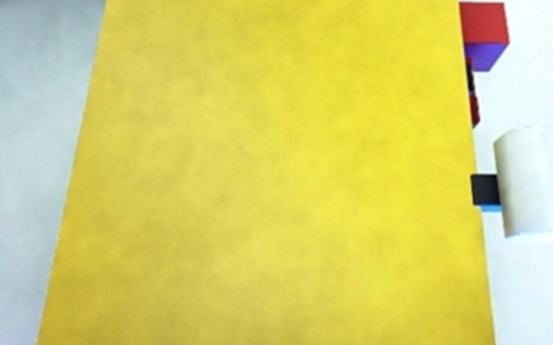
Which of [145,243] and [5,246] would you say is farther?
[5,246]

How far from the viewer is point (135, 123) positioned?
0.09 metres

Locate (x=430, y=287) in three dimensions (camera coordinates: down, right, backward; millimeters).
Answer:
(19, 26, -75)

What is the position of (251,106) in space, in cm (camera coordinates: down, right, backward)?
(-1.3, -0.5, -8.7)

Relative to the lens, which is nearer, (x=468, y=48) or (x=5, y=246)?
(x=468, y=48)

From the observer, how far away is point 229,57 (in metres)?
0.09

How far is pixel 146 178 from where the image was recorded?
0.09 m

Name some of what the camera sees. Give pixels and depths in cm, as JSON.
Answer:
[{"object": "yellow case", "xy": [271, 213], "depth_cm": 8.1}]

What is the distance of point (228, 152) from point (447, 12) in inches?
2.12

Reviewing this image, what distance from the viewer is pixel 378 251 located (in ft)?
0.25

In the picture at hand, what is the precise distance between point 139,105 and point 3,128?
0.10 metres

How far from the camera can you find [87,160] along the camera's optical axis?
0.285ft

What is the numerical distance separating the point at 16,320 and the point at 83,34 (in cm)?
10.1

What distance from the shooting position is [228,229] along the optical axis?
81 mm

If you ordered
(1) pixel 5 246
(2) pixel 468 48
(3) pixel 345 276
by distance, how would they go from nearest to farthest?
(3) pixel 345 276 → (2) pixel 468 48 → (1) pixel 5 246

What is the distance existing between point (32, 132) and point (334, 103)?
0.13m

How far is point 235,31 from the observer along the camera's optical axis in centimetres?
9.2

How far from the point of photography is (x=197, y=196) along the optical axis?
0.08m
